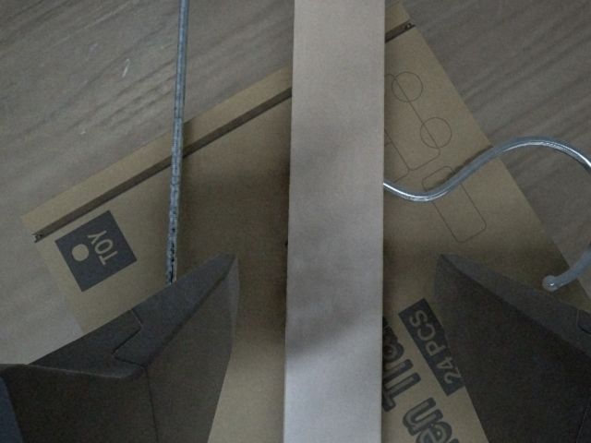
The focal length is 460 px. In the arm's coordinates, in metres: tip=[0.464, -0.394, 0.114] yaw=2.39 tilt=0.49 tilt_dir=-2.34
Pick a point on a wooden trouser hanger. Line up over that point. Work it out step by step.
Wooden trouser hanger: pixel (319, 288)
Spot straight below the gripper: (328, 272)
Error right in the picture ≈ -0.002 m
Error up in the picture ≈ -0.005 m
Picture right, in the arm's axes = (cos(yaw), sin(yaw)) = (cos(2.39), sin(2.39)) = (-0.731, 0.683)
Picture up, in the arm's axes = (-sin(yaw), cos(yaw)) = (-0.683, -0.731)
Move = error right * picture right + error up * picture up = -0.002 * (-0.731, 0.683) + (-0.005) * (-0.683, -0.731) = (0.005, 0.002) m
Goal = tip + move = (0.464, -0.394) + (0.005, 0.002) = (0.469, -0.392) m
Distance to move = sqrt(0.005^2 + 0.002^2) = 0.005 m
Lined up before moving (within 0.02 m)? 0.005 < 0.02, so yes
